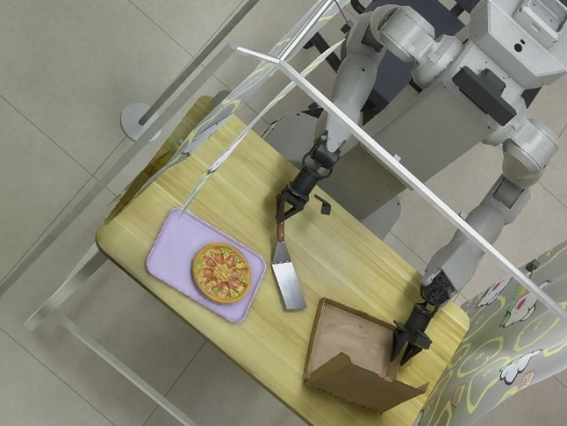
Between the round pizza at [233, 281] and the brown cardboard pizza box at [326, 376], what's the distance (m)? 0.36
Camera-to-metal spatula at [279, 259] range (m)? 4.59
Work out how far the brown cardboard pizza box at [326, 376] is from the camera's viewpoint. Give it in m. 4.39
Tell me the distance from the camera to the round pizza at [233, 281]. Give it in m. 4.50
I want to know how far the spot at [499, 257] is from the camera. Give it in m. 3.43
